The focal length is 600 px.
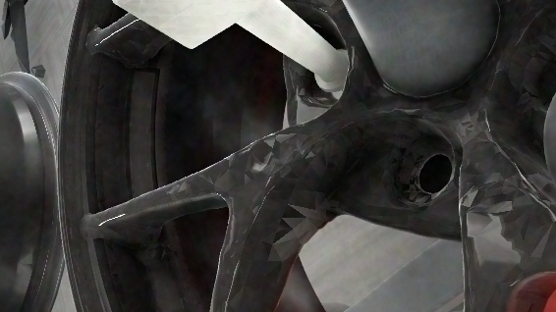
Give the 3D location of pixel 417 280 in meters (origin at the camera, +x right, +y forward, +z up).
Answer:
(0.130, 0.589, -0.117)

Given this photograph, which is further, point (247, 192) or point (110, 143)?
point (110, 143)

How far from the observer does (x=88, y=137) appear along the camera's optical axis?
1.164 ft

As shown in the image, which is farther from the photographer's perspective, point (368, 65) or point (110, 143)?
point (110, 143)

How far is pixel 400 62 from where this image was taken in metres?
0.236

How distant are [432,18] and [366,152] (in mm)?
72

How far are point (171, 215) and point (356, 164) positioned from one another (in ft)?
0.335

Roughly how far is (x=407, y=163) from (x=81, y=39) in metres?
0.216

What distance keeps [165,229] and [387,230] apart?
106.9 cm

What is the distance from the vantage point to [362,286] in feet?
4.560

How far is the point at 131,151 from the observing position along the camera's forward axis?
367 mm

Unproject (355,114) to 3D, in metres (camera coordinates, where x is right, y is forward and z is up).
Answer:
(0.032, 0.260, 0.018)

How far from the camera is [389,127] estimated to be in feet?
0.862

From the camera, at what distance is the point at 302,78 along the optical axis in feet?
1.004

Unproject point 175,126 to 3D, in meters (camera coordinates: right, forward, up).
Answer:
(-0.068, 0.388, 0.020)

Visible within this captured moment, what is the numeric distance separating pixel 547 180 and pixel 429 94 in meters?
0.064

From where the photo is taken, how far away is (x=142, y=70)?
0.378 m

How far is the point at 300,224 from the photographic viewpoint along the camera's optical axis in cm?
27.0

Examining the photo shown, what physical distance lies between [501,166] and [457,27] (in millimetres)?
58

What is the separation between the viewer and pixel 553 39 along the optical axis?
23.4 centimetres
